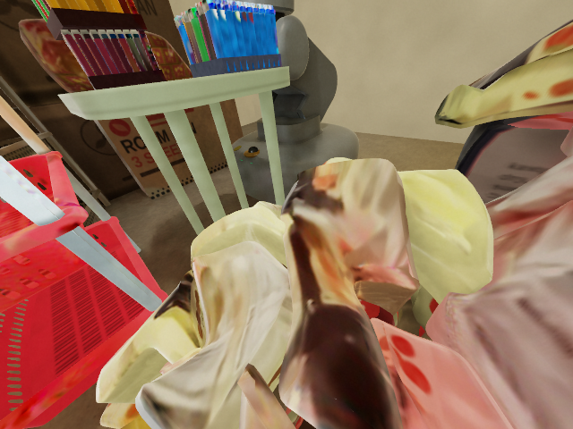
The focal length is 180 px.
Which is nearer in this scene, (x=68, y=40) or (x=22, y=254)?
(x=22, y=254)

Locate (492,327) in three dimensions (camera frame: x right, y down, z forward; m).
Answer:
(0.116, 0.064, 0.103)

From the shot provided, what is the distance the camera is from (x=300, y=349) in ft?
0.27

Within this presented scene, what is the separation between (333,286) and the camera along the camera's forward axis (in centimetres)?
11.8

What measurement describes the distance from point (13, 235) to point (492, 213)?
18.06 inches

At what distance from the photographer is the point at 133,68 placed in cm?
36.8

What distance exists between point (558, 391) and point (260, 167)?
0.68 meters

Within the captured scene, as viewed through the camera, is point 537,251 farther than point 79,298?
No

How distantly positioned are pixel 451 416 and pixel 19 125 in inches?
32.89

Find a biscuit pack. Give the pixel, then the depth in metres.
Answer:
[327, 278], 0.124 metres

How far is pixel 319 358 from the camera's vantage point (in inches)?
2.70

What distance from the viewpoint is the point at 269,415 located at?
0.07 metres

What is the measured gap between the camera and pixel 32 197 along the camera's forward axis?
0.19 metres

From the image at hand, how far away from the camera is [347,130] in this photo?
82.4 cm

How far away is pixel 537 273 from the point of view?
9.5 cm

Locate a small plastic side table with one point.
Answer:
[220,86]

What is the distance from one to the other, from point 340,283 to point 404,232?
5.2 centimetres

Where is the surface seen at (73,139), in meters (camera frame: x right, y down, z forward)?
(-1.018, -0.358, 0.872)
